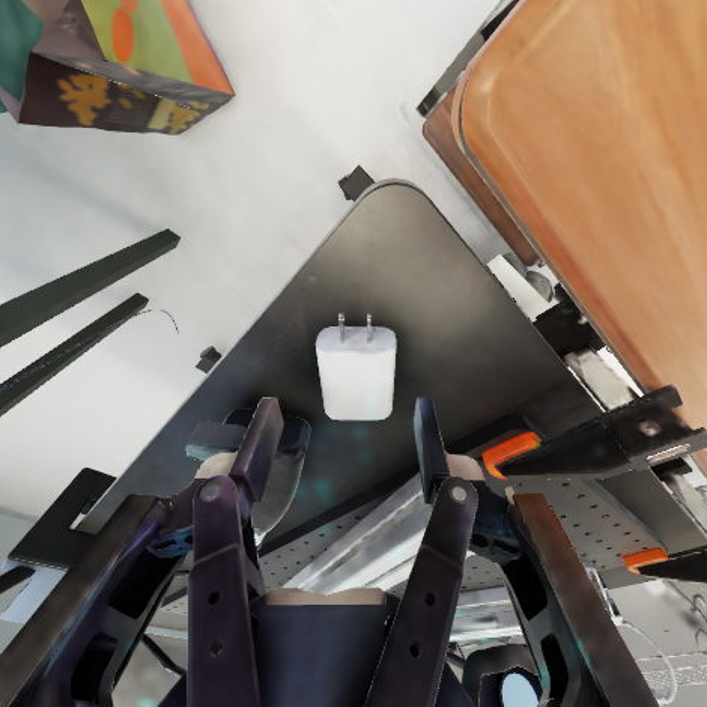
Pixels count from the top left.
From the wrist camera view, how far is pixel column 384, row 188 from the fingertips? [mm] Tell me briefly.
Distance from the fingertips to pixel column 384, row 188: 94 millimeters.
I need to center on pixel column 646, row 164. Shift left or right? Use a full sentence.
Relative to the gripper, pixel column 646, row 164 is on the right.
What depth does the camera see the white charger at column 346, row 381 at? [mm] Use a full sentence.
The picture puts the white charger at column 346, row 381 at a depth of 143 millimeters.
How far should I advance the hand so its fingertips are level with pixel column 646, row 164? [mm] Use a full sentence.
The approach-axis offset between the TCP and pixel column 646, row 164 is 14 millimeters.
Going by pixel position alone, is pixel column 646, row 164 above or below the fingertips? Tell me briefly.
Pixel column 646, row 164 appears above the fingertips in the photo.
